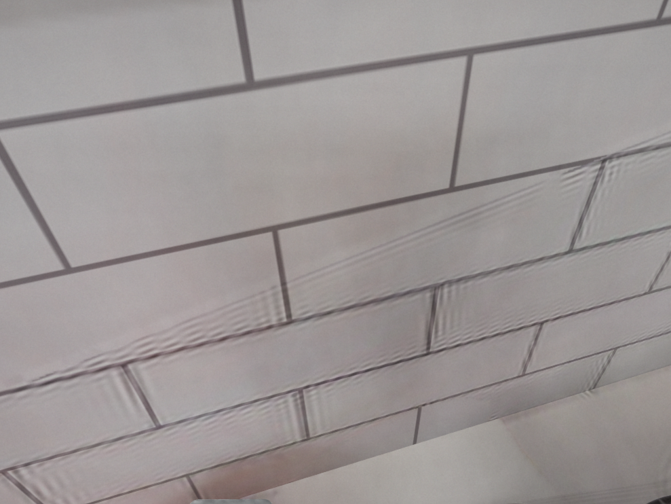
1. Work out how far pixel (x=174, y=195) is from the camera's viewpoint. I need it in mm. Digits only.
113
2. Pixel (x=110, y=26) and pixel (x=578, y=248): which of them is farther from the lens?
pixel (x=578, y=248)
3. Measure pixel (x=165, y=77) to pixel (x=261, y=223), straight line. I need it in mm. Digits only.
42
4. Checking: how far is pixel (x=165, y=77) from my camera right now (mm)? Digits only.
96
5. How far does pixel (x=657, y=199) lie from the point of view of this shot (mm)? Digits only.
165
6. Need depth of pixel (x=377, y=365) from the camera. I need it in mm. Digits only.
183
